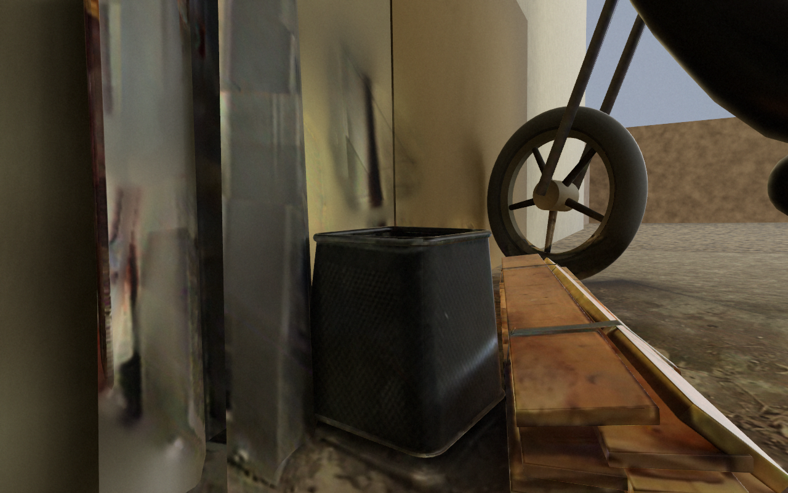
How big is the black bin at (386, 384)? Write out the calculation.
Physical span ≈ 20.0 cm
Edge pixels: (311, 346), (497, 337)
Apparent span = √((497 − 311)² + (346 − 337)²) = 186 px
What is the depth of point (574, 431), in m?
0.382
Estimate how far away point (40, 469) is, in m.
0.382
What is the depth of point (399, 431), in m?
0.406
